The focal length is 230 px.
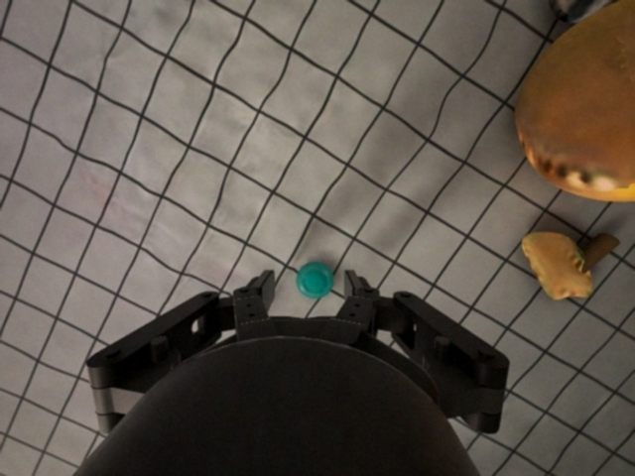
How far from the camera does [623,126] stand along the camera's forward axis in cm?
11.0

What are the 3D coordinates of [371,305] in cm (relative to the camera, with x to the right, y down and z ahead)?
(2.3, 2.9, 9.9)

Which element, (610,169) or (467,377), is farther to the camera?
(610,169)

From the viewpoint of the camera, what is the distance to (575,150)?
127 millimetres

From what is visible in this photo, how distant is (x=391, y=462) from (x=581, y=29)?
0.697 feet

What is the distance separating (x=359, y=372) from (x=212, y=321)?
10.5 centimetres

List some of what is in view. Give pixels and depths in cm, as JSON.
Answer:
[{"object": "teal cap", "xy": [315, 273], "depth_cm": 18.2}]

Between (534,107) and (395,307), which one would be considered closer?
(395,307)

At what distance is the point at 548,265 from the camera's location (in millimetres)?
171

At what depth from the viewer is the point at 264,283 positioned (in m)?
0.143

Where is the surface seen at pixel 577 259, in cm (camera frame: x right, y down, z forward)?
(19.3, 1.6, 17.1)

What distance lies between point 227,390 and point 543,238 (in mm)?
226

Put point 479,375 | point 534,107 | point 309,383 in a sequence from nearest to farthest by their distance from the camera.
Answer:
point 309,383 < point 479,375 < point 534,107

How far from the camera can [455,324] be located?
94mm

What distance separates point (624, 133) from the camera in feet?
0.363

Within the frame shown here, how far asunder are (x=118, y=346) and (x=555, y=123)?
0.757 ft

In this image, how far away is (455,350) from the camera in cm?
8.1

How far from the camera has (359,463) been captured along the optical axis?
0.078ft
